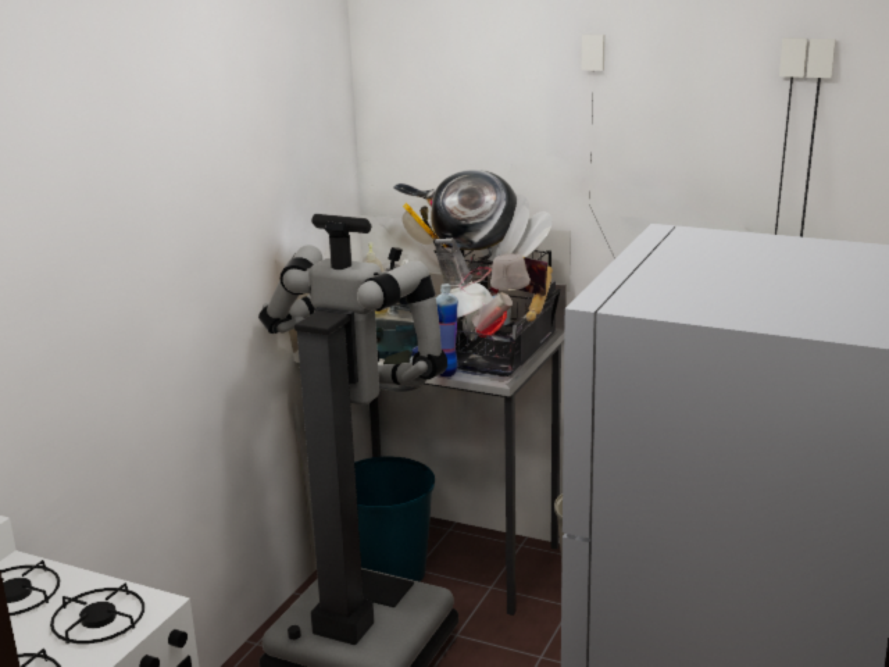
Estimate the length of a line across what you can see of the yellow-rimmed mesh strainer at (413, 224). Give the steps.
Physical size: about 13.3 cm
Edges: (404, 213), (430, 244)
Apparent size = sqrt((430 - 404)^2 + (244 - 213)^2) = 40 px
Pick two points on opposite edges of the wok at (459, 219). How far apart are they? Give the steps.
Physical size: about 26.4 cm
Edges: (451, 175), (466, 250)
Apparent size = sqrt((466 - 451)^2 + (250 - 175)^2) = 76 px
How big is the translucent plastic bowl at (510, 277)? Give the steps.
Physical size: about 11.7 cm
Edges: (510, 254), (510, 290)
Apparent size = 290 - 254 = 36 px
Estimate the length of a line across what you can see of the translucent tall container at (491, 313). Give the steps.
Physical size: about 14.3 cm
Edges: (475, 325), (509, 297)
Apparent size = sqrt((509 - 475)^2 + (325 - 297)^2) = 44 px
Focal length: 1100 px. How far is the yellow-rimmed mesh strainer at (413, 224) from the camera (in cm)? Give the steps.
Distance from the camera = focal length * physical size / apparent size = 1100 * 13.3 / 40 = 365.8 cm
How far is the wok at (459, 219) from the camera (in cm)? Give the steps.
Distance from the camera = focal length * physical size / apparent size = 1100 * 26.4 / 76 = 382.1 cm
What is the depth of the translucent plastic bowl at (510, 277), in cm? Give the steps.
Distance from the camera = focal length * physical size / apparent size = 1100 * 11.7 / 36 = 357.5 cm
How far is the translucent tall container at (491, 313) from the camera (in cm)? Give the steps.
Distance from the camera = focal length * physical size / apparent size = 1100 * 14.3 / 44 = 357.5 cm
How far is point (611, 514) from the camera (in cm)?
211.2
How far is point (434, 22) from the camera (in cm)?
371.3
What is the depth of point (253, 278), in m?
3.500
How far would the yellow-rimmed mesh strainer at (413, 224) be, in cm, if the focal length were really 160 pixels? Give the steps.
Distance from the camera = focal length * physical size / apparent size = 160 * 13.3 / 40 = 53.2 cm
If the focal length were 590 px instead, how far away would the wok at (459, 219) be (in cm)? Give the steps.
Distance from the camera = focal length * physical size / apparent size = 590 * 26.4 / 76 = 204.9 cm
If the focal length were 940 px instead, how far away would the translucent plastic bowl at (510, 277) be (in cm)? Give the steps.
Distance from the camera = focal length * physical size / apparent size = 940 * 11.7 / 36 = 305.5 cm
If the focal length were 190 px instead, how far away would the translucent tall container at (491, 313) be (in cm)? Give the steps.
Distance from the camera = focal length * physical size / apparent size = 190 * 14.3 / 44 = 61.8 cm
